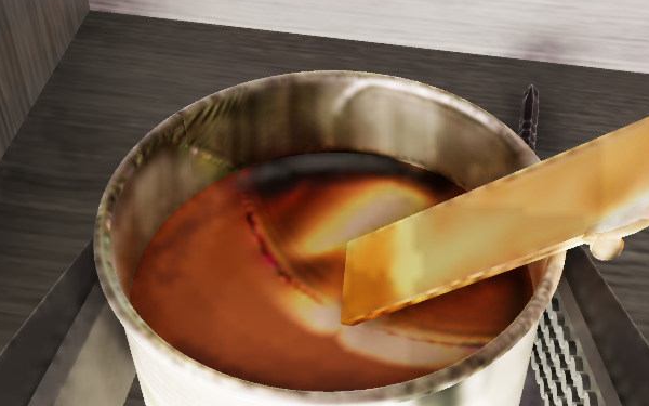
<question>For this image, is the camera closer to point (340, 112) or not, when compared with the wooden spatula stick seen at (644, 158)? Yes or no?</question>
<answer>no</answer>
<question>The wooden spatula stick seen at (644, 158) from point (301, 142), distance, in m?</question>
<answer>0.064 m</answer>
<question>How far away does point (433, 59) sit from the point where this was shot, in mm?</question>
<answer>357 mm</answer>
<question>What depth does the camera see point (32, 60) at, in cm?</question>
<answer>32.7 cm</answer>
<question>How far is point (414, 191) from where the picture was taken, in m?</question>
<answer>0.163 m</answer>
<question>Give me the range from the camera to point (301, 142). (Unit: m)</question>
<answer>0.165 m</answer>
